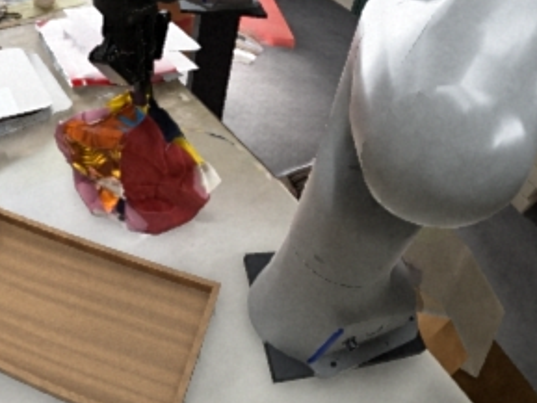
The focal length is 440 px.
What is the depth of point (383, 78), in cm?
20.7
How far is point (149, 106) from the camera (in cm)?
49.1
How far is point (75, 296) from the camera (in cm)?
47.5
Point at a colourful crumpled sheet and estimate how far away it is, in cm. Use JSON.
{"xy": [125, 156], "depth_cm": 50.3}
